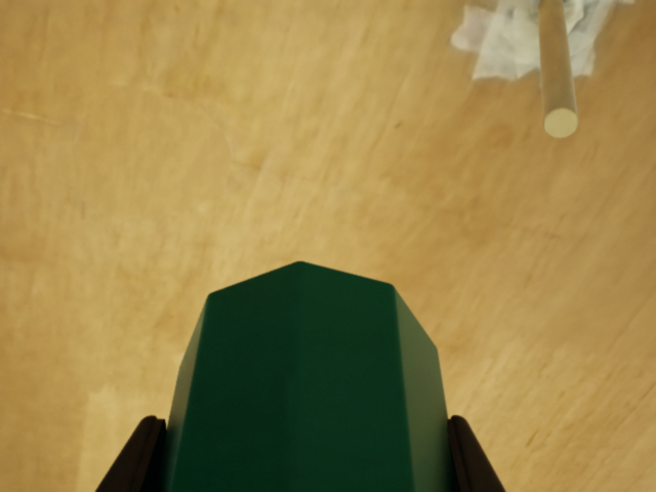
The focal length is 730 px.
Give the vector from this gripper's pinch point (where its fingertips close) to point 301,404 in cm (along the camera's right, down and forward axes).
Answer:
(0.0, -1.1, -2.2)

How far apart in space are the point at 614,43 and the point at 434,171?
0.212ft

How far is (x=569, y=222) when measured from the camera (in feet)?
0.829

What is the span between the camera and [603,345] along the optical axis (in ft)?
0.958

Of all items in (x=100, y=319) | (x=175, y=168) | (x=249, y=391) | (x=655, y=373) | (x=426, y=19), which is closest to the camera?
(x=249, y=391)

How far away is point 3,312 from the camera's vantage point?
0.272 m

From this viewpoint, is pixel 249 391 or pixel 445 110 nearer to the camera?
pixel 249 391

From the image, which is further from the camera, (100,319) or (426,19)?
(100,319)

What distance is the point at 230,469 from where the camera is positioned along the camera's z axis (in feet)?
0.250

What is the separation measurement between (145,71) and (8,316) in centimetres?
11.8

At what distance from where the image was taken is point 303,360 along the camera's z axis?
0.084 metres

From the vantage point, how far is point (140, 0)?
20.0 centimetres

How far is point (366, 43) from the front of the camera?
8.26 inches

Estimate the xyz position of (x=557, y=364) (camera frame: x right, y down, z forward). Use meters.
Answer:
(0.093, 0.048, 0.298)

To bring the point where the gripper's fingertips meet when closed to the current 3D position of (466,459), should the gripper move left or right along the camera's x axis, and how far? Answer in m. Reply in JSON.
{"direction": "right", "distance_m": 0.019}

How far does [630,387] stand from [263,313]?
260 millimetres

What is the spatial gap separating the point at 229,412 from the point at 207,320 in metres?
0.018

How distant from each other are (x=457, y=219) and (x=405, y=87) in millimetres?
54

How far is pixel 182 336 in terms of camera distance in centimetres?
28.2

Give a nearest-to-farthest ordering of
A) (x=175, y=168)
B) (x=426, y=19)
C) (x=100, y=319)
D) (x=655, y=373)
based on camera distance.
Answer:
1. (x=426, y=19)
2. (x=175, y=168)
3. (x=100, y=319)
4. (x=655, y=373)

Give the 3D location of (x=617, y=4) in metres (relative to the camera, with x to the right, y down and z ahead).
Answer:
(0.081, -0.067, 0.205)

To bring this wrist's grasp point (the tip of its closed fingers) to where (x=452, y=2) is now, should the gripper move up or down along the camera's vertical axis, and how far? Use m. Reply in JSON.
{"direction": "up", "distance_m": 0.096}

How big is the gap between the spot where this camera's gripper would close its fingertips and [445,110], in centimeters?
14.6

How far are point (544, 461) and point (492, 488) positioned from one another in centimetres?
27.7

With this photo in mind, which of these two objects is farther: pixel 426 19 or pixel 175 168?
pixel 175 168

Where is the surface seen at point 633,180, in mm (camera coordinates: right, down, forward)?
(101, -22, 242)

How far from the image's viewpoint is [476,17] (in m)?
0.206
